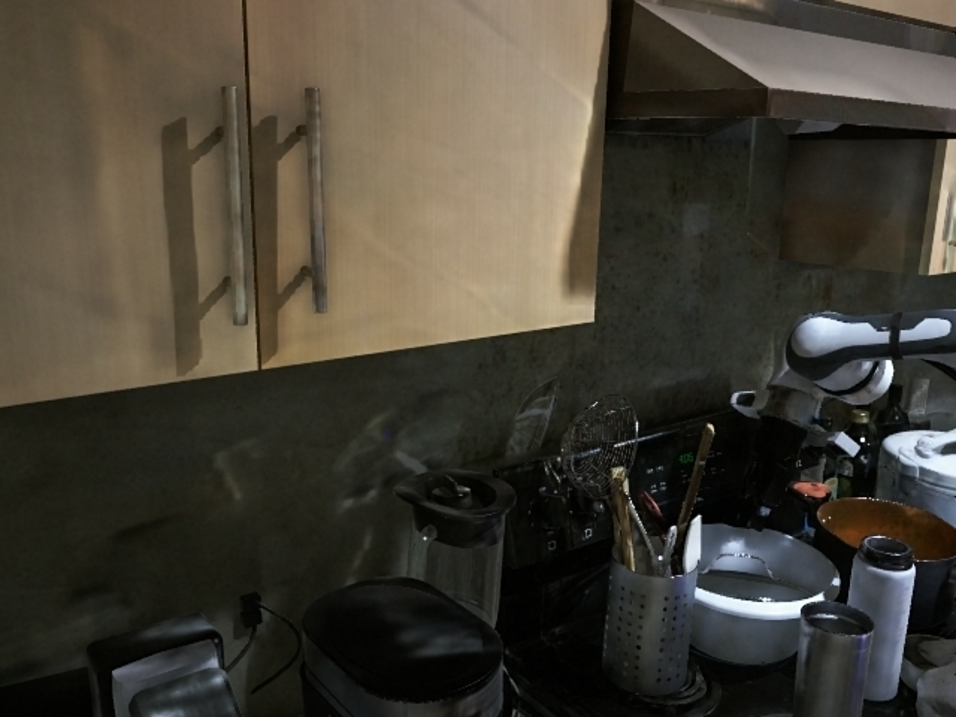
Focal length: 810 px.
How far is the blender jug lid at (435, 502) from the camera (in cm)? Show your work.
Physical size ≈ 13.8 cm
Edges: (394, 495), (503, 516)
Size in pixels = √((503 - 394)² + (516 - 495)²) = 111 px
Distance = focal length · physical size / size in pixels = 810 · 13.8 / 111 = 100.7 cm
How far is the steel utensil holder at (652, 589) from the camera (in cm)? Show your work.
Physical size ≈ 11.6 cm
Edges: (605, 616), (691, 625)
Size in pixels = √((691 - 605)² + (625 - 616)²) = 86 px
Distance = focal length · physical size / size in pixels = 810 · 11.6 / 86 = 109.3 cm
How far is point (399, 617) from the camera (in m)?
0.819
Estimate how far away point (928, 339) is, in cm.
106.4
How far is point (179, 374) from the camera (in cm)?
67.6
